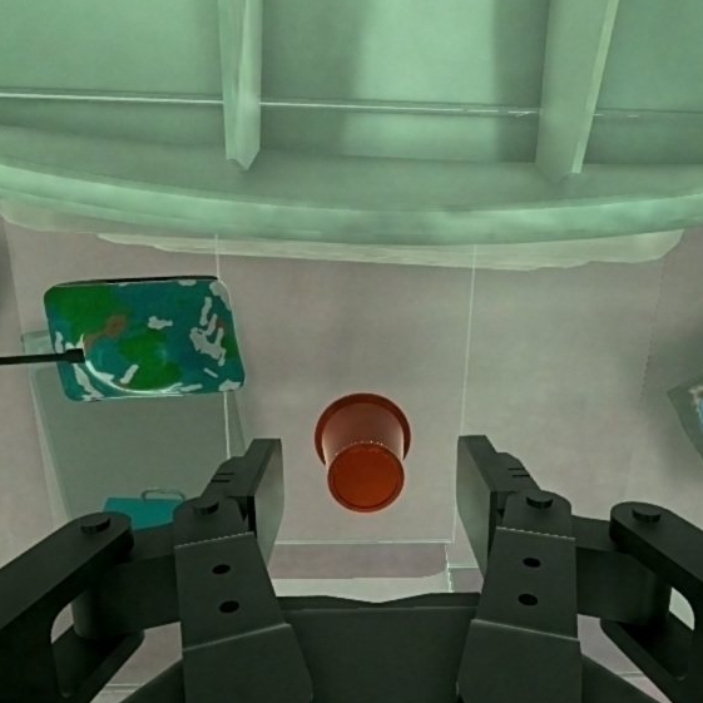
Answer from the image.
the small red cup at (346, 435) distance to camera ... 6.5 inches
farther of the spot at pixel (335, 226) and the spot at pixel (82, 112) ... the spot at pixel (82, 112)
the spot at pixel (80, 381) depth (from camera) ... 6.4 inches
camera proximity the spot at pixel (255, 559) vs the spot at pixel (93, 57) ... the spot at pixel (255, 559)
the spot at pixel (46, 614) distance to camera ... 3.4 inches
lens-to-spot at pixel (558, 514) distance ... 4.1 inches
